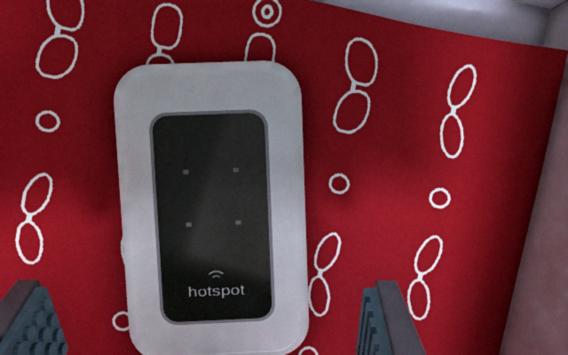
How far does the camera sit from the spot at x=230, y=17? Use centimeters.
15.2

How far does the camera sit from the spot at x=197, y=55? Use centimeters.
15.3

How far does the camera sit from the white wifi router at x=196, y=296? Use centimeters.
14.3

How far does the camera sit from the spot at x=456, y=194? Use centimeters.
15.4

How far does the camera sit from the spot at x=458, y=4? Use centimeters.
16.5

How far does the camera sit from the spot at x=121, y=237? Use centimeters.
15.5

